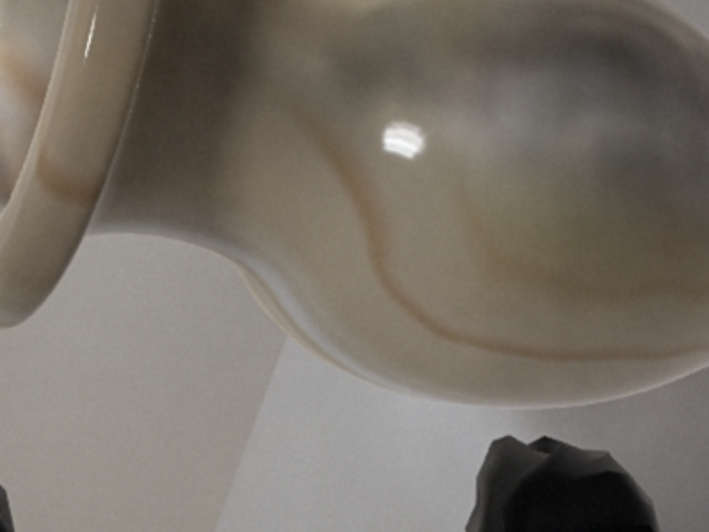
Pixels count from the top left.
Query: I need to know: is the spot at pixel (445, 417) nearer the camera than the spot at pixel (491, 137) is? (Y/N)
Result: N.
Query: Can you tell how far the marble vase @ (418, 125) is from the camera?
Result: 12.2 cm.
Query: How far from the spot at pixel (491, 137) is the marble vase @ (418, 125)?
Result: 0.9 cm.
Query: the depth at the spot at pixel (381, 381)?
Result: 14.7 cm.
Query: In this picture, how far from the camera is the spot at pixel (622, 433)?
Result: 28.9 cm.
Query: Which object, the spot at pixel (523, 157) or the spot at pixel (125, 15), has more distance to the camera?
Result: The spot at pixel (523, 157).
